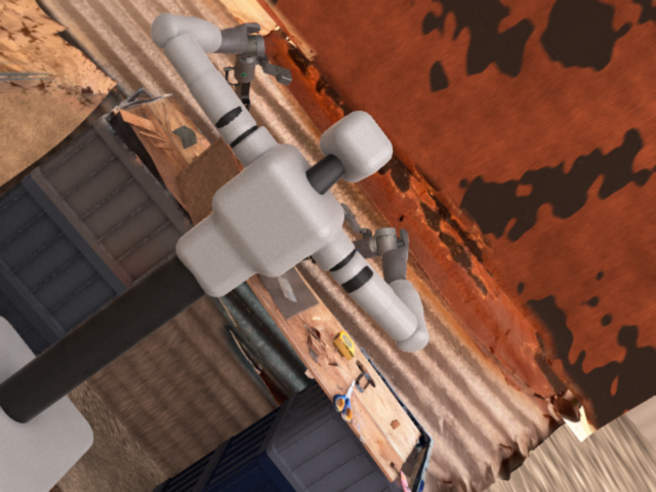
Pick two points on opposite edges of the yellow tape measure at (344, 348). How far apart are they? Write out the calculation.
Real span ≈ 8.8 cm
Edge pixels: (335, 334), (351, 358)
Span in pixels = √((351 - 335)² + (358 - 334)²) = 29 px
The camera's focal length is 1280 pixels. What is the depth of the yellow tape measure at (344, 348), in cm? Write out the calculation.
Distance from the camera = focal length · real span / span in pixels = 1280 · 8.8 / 29 = 388.4 cm
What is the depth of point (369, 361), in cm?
399.5
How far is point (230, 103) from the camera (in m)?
3.10
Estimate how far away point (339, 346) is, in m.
3.80
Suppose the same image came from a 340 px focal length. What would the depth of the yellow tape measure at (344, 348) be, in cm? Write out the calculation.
Distance from the camera = focal length · real span / span in pixels = 340 · 8.8 / 29 = 103.2 cm
